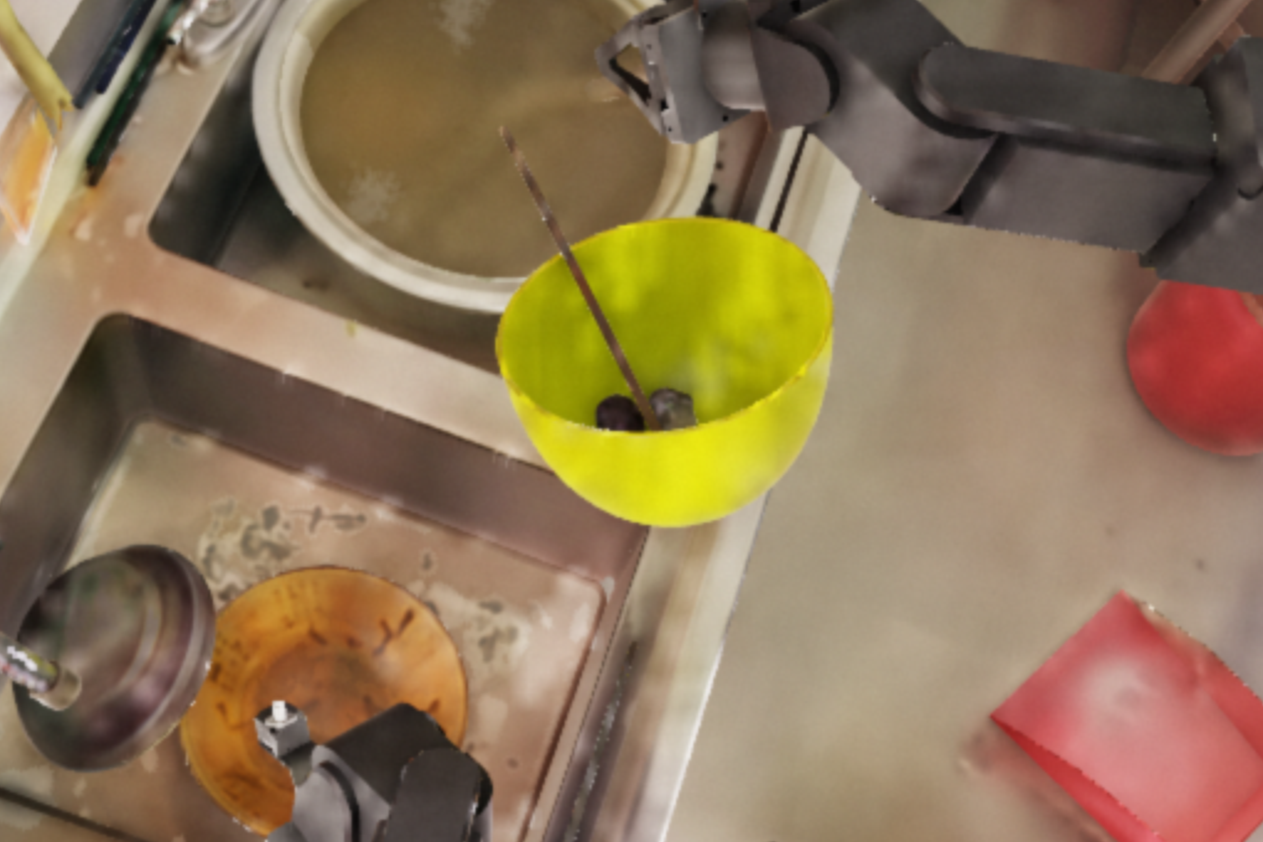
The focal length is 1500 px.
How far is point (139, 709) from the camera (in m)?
1.02
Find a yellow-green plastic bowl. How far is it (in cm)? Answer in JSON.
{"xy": [709, 340], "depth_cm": 105.3}
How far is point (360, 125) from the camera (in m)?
1.19
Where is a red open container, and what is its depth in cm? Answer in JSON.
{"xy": [1095, 704], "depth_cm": 187.6}
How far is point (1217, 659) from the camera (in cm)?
185.8
